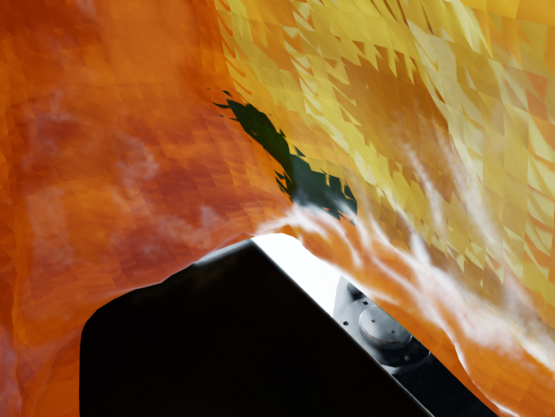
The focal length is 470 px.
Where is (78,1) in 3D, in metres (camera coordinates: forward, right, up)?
(0.112, -0.047, 0.049)

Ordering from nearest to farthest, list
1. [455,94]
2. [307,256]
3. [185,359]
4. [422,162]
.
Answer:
1. [455,94]
2. [422,162]
3. [185,359]
4. [307,256]

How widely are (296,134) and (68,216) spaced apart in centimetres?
6.7

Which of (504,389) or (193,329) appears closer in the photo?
(504,389)

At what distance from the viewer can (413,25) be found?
0.216ft

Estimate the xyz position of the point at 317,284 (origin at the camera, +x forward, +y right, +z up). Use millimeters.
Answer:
(879, 75, -142)

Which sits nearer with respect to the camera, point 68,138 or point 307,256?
point 68,138

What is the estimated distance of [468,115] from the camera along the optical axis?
6.7 centimetres

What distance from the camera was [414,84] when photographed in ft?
0.260

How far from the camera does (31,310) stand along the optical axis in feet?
0.418

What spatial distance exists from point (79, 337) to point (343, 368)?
0.078 meters

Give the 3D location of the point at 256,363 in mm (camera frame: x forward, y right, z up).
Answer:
(133, -6, -44)

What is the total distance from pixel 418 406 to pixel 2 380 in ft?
0.317

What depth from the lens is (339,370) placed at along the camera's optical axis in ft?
0.431

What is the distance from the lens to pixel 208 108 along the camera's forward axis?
0.131 meters

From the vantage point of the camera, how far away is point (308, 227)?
16.7 centimetres

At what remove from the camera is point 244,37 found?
0.104m

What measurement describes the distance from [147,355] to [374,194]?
7.9cm

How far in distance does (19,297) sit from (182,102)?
0.218 feet

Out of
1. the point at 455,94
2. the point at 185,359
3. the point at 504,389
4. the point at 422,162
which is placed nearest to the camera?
the point at 455,94

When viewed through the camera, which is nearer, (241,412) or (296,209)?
(241,412)

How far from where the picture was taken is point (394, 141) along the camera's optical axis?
97 mm

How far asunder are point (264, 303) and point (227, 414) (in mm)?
41
